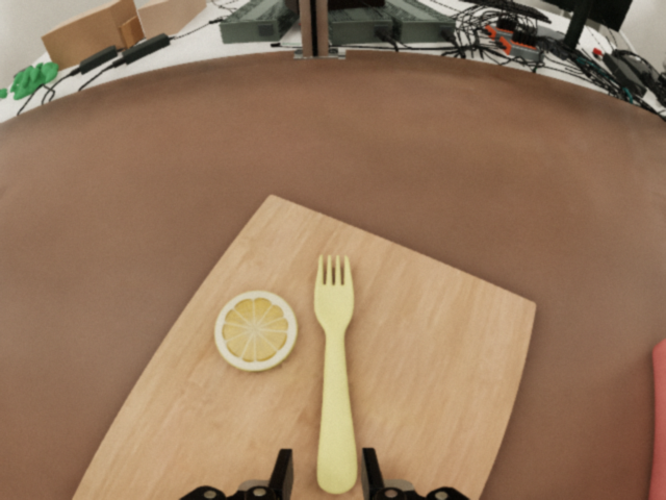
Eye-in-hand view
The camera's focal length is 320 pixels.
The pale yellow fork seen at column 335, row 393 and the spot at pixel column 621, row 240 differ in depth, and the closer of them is the pale yellow fork seen at column 335, row 393.
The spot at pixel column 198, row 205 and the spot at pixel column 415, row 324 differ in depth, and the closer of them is the spot at pixel column 415, row 324.
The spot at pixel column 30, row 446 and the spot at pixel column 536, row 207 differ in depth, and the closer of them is the spot at pixel column 30, row 446.
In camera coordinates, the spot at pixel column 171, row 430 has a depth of 17.1 centimetres.
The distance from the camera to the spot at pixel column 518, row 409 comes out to 18.8 centimetres.
